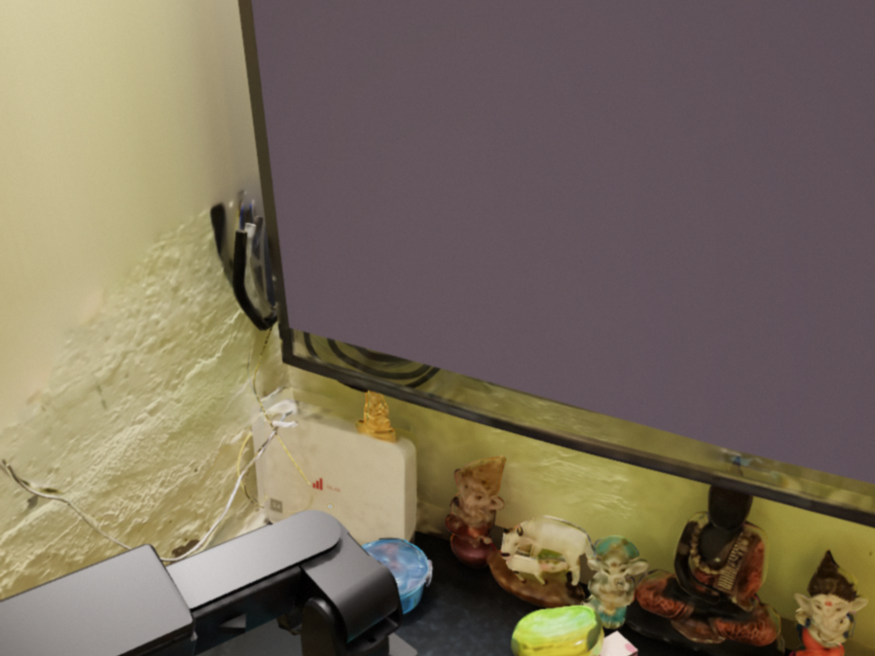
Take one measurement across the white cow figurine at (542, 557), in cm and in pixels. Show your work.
Physical span ≈ 10.9 cm
Edge pixels: (530, 602), (555, 516)
Span in the image = √((555 − 530)² + (602 − 516)²) = 90 px
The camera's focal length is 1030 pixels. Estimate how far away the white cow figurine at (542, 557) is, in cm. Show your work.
Depth = focal length × physical span / span in the image = 1030 × 10.9 / 90 = 124.7 cm
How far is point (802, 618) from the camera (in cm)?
111.6
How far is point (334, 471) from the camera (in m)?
1.263
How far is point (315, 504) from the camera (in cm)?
130.0
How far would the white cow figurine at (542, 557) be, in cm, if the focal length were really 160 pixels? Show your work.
Depth = focal length × physical span / span in the image = 160 × 10.9 / 90 = 19.4 cm
